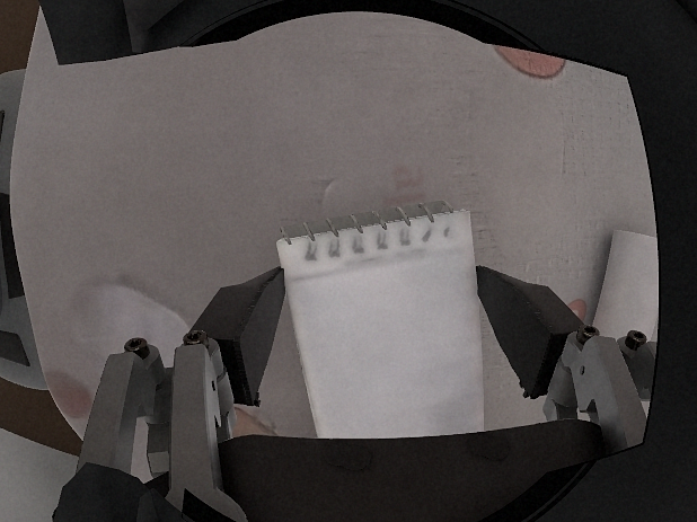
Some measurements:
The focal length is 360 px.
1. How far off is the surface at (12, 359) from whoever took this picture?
38.1 cm
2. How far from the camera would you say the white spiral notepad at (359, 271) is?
12.6 cm
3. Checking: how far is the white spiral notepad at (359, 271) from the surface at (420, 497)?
9.3 cm
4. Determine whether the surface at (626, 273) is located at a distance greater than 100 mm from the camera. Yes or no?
yes
